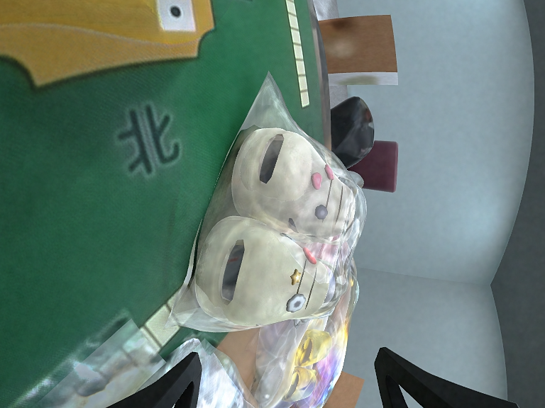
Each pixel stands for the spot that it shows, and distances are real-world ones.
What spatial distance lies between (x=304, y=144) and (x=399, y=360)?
0.219 metres

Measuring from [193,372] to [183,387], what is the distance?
1.3 cm

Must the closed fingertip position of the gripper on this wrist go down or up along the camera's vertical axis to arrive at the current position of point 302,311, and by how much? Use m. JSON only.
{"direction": "down", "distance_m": 0.049}

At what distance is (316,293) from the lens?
10.63 inches

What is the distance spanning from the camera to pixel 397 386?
8.1 cm

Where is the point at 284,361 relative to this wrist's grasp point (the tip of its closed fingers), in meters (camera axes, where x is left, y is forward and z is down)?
(-0.016, 0.314, 0.236)

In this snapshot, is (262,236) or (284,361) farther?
(284,361)

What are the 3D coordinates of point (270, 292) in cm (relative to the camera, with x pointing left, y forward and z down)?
(0.2, 21.2, 8.1)

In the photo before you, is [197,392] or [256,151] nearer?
[197,392]

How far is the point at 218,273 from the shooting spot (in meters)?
0.199

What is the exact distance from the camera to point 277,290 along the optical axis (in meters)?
0.220

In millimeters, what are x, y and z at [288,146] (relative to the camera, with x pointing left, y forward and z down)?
(-16, 239, -58)

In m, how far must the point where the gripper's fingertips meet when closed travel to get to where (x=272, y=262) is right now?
0.115

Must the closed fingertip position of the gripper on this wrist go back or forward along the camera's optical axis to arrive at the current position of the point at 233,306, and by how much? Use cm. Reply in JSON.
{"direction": "forward", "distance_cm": 10.0}

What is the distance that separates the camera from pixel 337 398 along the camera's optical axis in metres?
0.766

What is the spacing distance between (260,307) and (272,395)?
33.4 centimetres

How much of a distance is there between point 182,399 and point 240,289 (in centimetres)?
11.8

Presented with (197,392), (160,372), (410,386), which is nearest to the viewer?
(410,386)

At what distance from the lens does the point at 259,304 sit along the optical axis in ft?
0.675

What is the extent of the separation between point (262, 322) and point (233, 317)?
3.6cm

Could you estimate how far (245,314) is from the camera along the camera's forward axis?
20.5cm

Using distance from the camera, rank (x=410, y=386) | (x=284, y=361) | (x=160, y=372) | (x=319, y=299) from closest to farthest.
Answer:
(x=410, y=386)
(x=160, y=372)
(x=319, y=299)
(x=284, y=361)

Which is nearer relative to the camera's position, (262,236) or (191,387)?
(191,387)

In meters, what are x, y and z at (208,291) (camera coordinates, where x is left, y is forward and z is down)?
(0.057, 0.201, 0.077)

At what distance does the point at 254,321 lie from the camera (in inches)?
8.60

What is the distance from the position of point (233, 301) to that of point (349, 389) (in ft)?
3.293

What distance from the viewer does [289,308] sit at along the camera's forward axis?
24.0 cm
